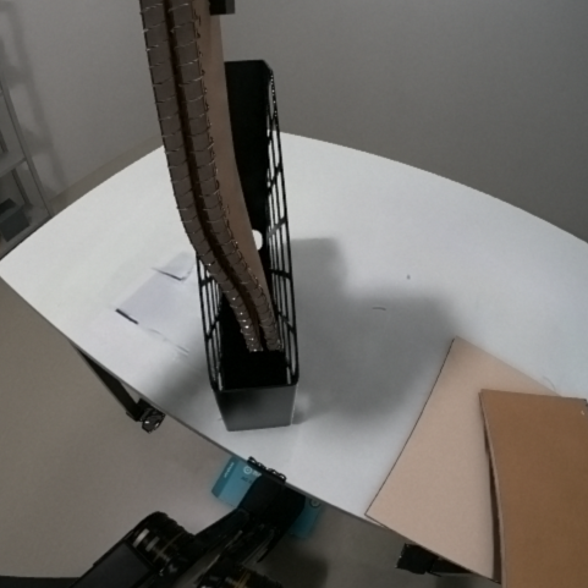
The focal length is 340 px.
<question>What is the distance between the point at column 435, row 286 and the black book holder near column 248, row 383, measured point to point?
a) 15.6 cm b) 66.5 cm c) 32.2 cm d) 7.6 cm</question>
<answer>c)</answer>
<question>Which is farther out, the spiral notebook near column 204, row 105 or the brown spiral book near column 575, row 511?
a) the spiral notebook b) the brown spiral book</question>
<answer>b)</answer>
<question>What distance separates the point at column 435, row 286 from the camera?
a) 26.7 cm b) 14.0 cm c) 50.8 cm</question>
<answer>c)</answer>
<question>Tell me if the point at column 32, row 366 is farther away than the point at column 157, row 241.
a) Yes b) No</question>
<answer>a)</answer>
